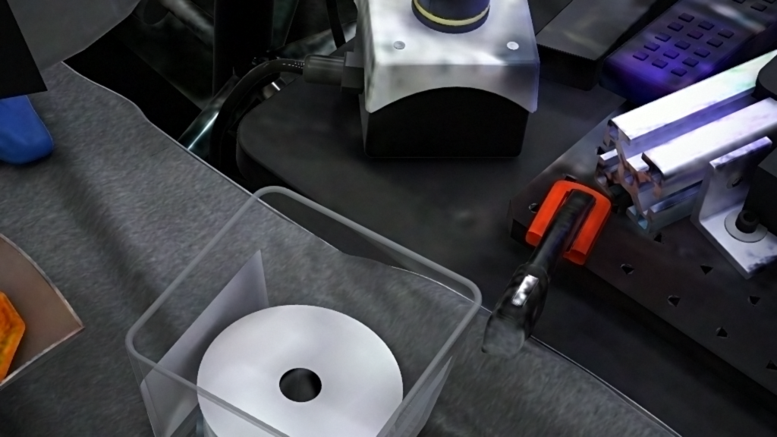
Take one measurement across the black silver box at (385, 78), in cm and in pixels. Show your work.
Real size ≈ 11.3 cm
Edge pixels: (302, 78), (538, 78)
Size in the image = 538 − 302 = 236 px
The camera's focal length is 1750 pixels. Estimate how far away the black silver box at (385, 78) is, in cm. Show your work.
Distance from the camera = focal length × real size / size in the image = 1750 × 11.3 / 236 = 83.8 cm
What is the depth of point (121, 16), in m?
0.404
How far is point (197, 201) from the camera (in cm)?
79.3
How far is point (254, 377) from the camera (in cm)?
68.3
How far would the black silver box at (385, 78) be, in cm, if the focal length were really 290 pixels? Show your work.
Distance from the camera = focal length × real size / size in the image = 290 × 11.3 / 236 = 13.9 cm
